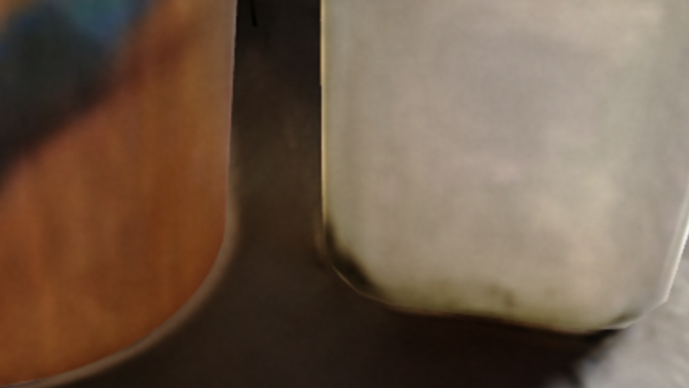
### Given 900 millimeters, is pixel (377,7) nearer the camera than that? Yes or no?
yes

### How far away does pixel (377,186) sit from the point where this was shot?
511 millimeters from the camera.

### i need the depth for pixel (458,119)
Roughly 478 millimeters from the viewpoint.

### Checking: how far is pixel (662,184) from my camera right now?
491 millimeters.

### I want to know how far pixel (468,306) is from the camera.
560 millimeters, roughly.

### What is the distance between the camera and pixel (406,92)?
472 millimeters.

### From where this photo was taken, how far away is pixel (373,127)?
Maybe 489 millimeters.

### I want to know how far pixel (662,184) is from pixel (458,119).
The distance is about 101 millimeters.

